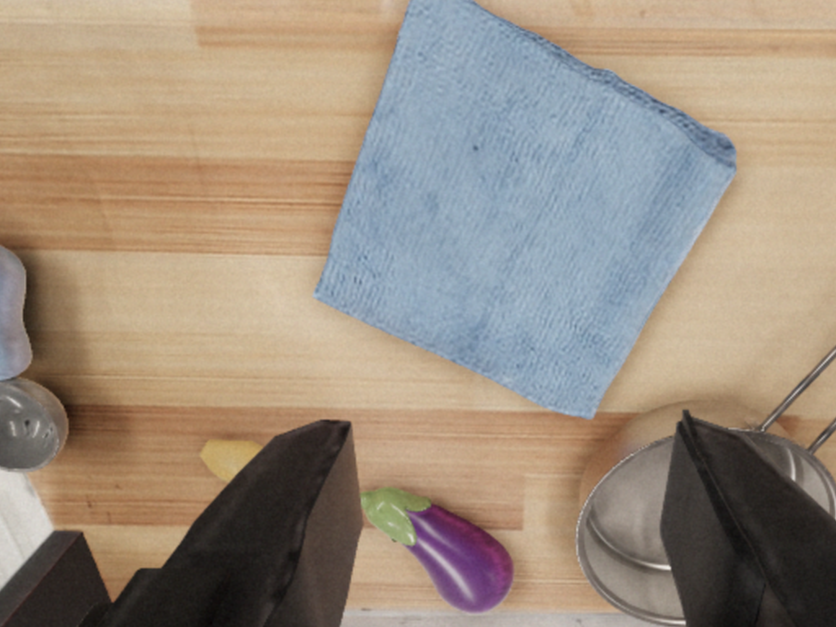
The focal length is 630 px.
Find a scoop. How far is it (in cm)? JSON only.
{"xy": [4, 409], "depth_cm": 23.6}
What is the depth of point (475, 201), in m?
0.197
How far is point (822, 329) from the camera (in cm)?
22.5
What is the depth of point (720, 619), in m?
0.080
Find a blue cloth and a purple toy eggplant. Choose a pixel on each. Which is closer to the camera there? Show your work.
Blue cloth: pixel (606, 185), depth ≈ 19.5 cm
Purple toy eggplant: pixel (417, 523), depth ≈ 25.5 cm
Comparison: 19.5 < 25.5
Closer: blue cloth
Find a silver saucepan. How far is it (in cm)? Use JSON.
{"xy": [639, 554], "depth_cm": 27.6}
